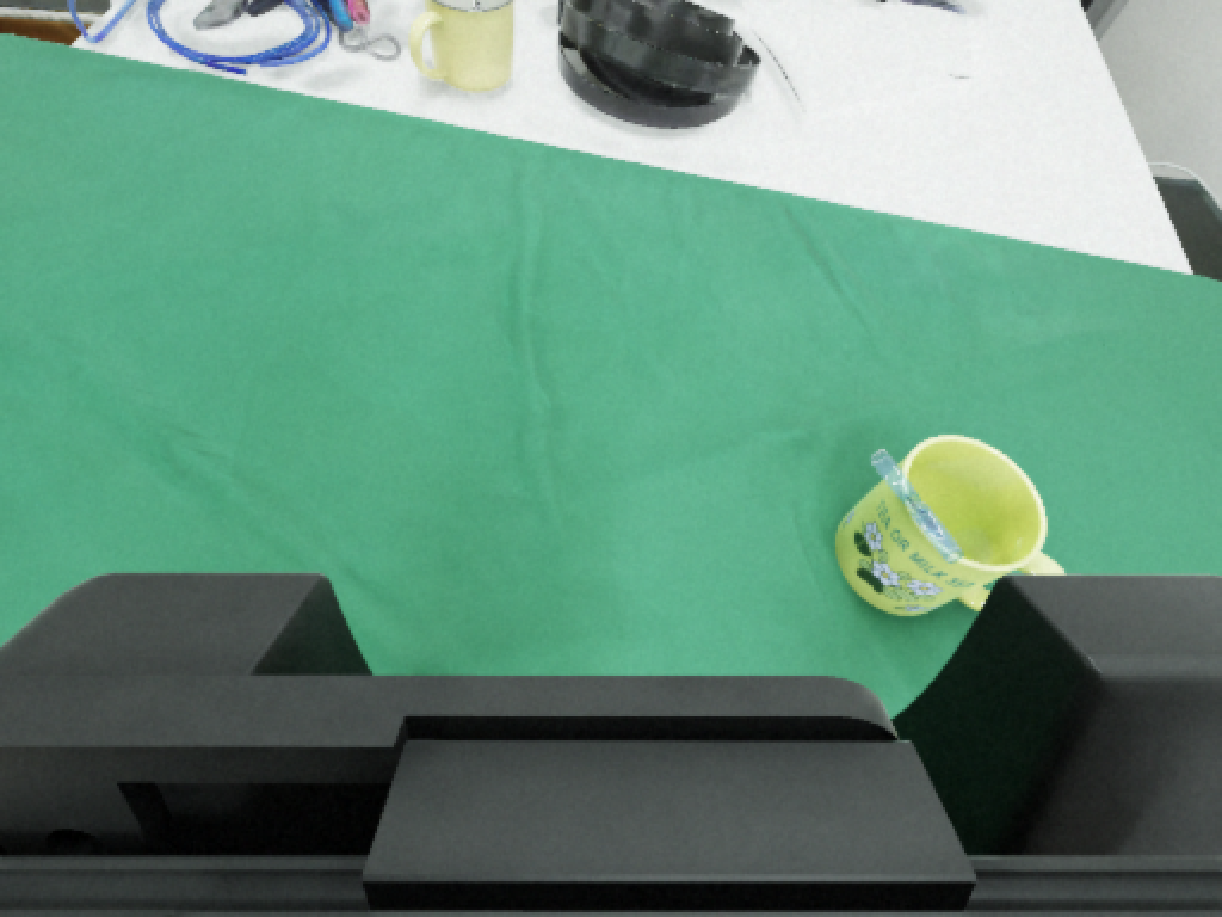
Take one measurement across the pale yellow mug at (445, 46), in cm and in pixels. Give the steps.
True size ≈ 10.7 cm
Edges: (408, 46), (513, 46)
Size in the image = 513 − 408 = 105 px
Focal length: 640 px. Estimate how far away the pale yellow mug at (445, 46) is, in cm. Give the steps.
Depth = focal length × true size ÷ size in the image = 640 × 10.7 ÷ 105 = 65.2 cm
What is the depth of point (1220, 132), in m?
1.348
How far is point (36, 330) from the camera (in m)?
0.447
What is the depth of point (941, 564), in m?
0.361
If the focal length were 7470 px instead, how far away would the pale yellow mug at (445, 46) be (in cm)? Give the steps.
Depth = focal length × true size ÷ size in the image = 7470 × 10.7 ÷ 105 = 761.2 cm
